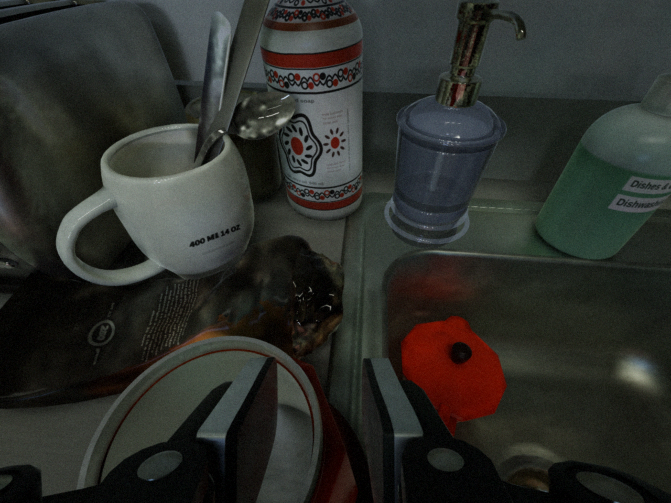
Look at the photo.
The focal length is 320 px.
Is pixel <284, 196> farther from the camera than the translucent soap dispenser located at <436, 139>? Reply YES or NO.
YES
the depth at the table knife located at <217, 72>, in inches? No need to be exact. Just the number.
9
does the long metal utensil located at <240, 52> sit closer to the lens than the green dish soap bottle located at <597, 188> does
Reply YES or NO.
YES
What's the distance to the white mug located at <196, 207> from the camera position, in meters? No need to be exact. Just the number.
0.22
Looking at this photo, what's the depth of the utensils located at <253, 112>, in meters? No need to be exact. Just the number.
0.25
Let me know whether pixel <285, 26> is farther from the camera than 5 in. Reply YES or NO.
YES
